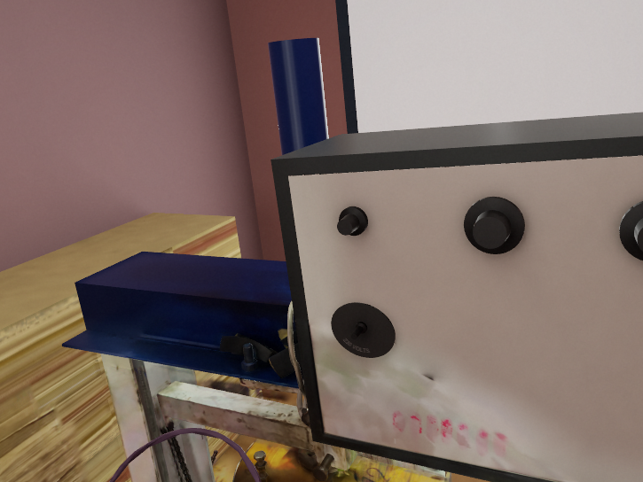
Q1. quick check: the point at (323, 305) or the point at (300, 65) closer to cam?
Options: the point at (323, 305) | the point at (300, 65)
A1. the point at (323, 305)

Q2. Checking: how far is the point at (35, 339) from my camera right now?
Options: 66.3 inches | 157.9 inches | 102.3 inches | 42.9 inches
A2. 66.3 inches

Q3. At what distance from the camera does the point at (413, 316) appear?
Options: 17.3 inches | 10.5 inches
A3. 17.3 inches

